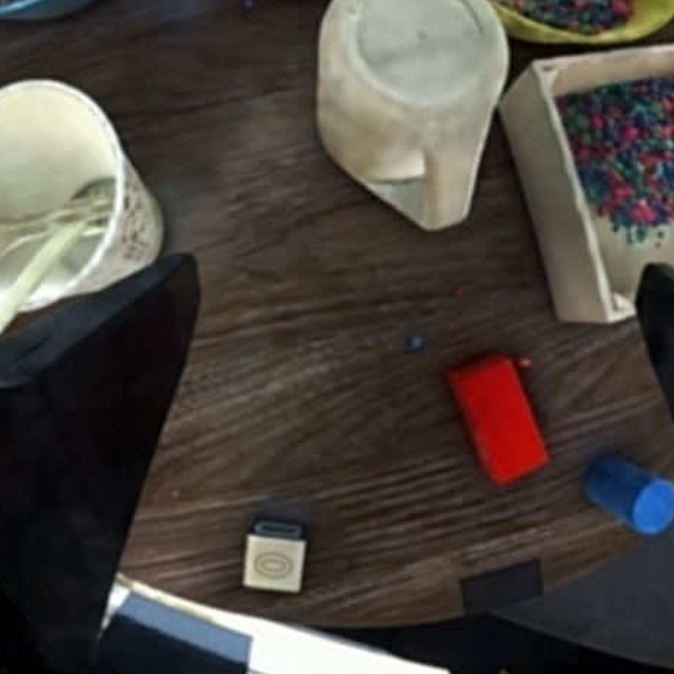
(1) If you measured the red block at pixel x=515, y=449 with a tape, what would you get along its longest side, in inches?
Solution: 2.5 inches
(2) How far do you reckon the light brown box at pixel x=646, y=119 is from the red block at pixel x=515, y=449, in inches?
Solution: 8.3 inches
(3) How far from the camera would you say the light brown box at pixel x=646, y=119 is, in inches?
Solution: 12.6 inches
